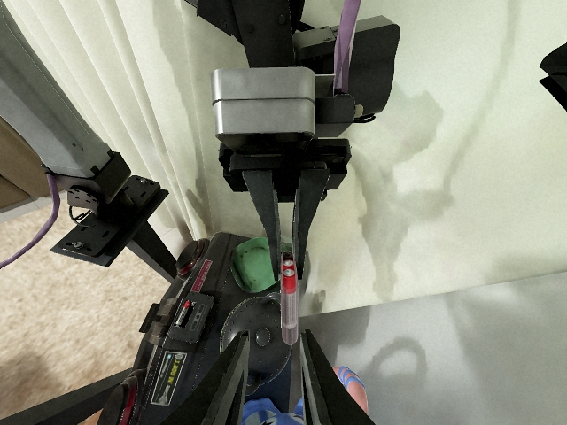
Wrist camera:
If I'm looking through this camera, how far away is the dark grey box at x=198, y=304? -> 38.2 centimetres.
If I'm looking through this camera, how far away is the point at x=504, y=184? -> 14.7 centimetres.
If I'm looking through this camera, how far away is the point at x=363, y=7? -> 18.6 centimetres.
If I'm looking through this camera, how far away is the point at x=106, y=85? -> 52.2 centimetres.
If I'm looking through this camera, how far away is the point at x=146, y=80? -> 32.4 centimetres.
